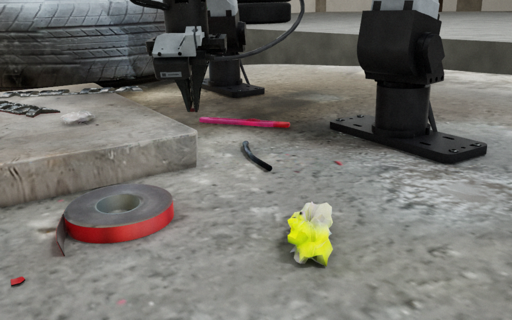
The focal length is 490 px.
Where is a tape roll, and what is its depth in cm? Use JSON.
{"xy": [143, 216], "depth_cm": 37.8}
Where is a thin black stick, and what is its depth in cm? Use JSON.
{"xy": [244, 143], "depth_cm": 57.9}
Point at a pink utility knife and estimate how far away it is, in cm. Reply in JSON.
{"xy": [232, 121], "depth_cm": 69.8}
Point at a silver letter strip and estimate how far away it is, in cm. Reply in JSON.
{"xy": [20, 109], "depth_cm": 63.5}
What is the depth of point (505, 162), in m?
0.514
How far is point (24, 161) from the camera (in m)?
0.435
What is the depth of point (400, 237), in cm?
36.3
